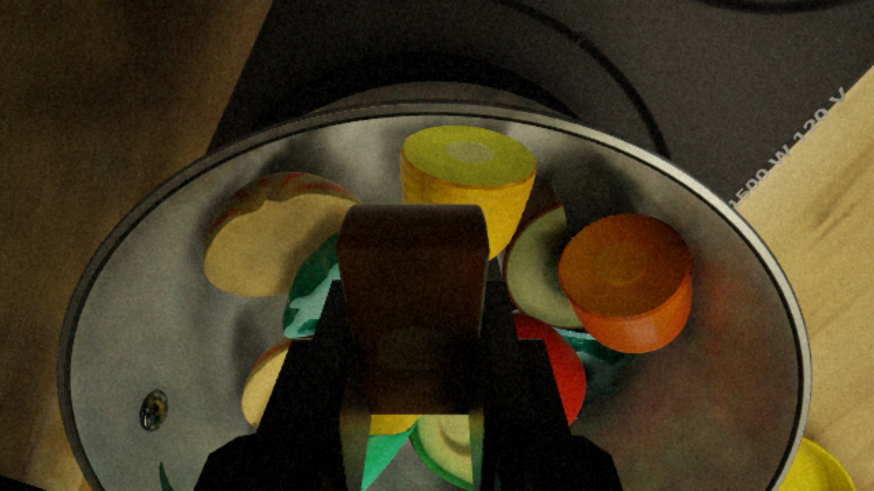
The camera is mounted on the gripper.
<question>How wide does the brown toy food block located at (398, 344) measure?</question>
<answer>2.2 cm.</answer>
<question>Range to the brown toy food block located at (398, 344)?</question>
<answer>8.9 cm.</answer>
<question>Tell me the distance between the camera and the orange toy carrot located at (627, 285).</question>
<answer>14.4 cm.</answer>
